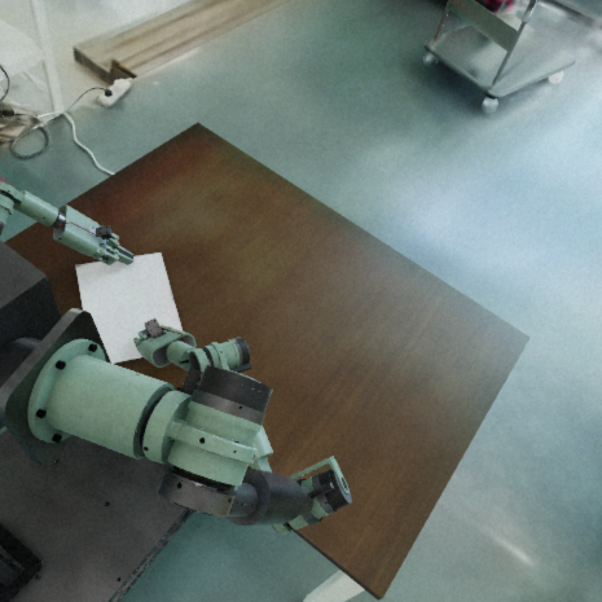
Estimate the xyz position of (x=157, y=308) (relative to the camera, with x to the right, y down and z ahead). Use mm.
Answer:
(-360, 19, 1391)

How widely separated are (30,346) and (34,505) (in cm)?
97.9

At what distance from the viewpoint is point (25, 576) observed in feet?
4.41

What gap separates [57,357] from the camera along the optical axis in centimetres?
64.1

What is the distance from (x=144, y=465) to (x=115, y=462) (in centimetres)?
7.7

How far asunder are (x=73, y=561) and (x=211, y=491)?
1031mm

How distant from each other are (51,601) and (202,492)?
103.5 centimetres

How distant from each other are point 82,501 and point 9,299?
1.02m

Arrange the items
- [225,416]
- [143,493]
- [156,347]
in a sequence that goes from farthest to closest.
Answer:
[143,493] > [156,347] > [225,416]

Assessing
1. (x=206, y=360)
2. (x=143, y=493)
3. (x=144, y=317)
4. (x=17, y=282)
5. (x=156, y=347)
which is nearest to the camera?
(x=17, y=282)

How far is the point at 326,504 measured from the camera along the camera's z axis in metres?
0.93

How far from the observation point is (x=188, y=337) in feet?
3.86

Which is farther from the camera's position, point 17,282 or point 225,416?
point 17,282

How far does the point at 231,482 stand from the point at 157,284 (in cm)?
91.1

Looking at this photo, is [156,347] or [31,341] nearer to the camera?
[31,341]

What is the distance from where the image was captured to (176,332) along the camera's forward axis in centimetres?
118.0

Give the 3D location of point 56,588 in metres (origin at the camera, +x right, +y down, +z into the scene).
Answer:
(-0.596, 0.697, 1.355)

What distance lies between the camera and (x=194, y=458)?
23.50 inches

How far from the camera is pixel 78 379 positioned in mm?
643

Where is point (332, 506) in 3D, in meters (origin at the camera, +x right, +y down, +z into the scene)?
(0.051, 0.344, 0.931)

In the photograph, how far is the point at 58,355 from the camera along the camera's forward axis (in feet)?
2.11

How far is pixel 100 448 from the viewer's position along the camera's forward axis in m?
1.56
